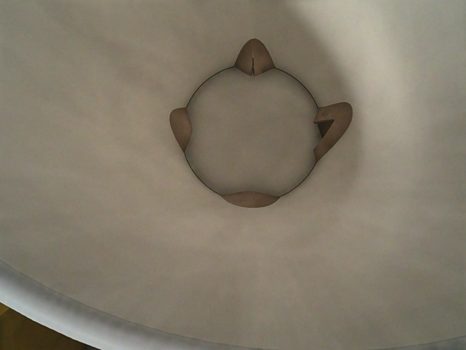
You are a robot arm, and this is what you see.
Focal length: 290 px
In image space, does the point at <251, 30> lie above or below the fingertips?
above
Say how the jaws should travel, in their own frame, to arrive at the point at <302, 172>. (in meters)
right by 0.025, up by 0.013 and forward by 0.034
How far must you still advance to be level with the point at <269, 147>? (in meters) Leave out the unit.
0.041
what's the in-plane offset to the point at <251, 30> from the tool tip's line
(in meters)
right by 0.002 and up by 0.065
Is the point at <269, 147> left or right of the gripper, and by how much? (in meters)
right by 0.011
